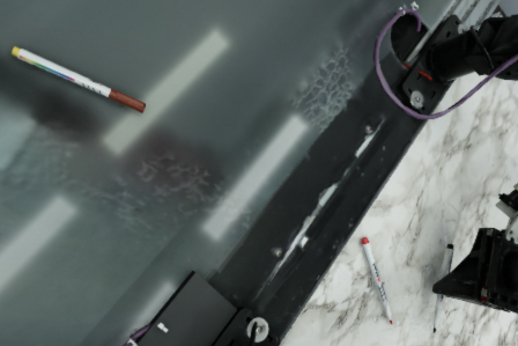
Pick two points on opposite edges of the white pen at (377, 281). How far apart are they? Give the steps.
Physical span: about 13.5 cm
Edges: (363, 237), (391, 322)
Span in the image = sqrt((391 - 363)^2 + (322 - 237)^2) = 89 px
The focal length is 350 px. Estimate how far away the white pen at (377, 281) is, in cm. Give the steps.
Depth = focal length * physical span / span in the image = 350 * 13.5 / 89 = 53.1 cm
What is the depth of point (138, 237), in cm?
40.0
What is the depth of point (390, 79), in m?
0.566
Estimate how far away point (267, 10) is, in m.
0.489
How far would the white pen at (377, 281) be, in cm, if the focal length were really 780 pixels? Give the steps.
Depth = focal length * physical span / span in the image = 780 * 13.5 / 89 = 118.3 cm
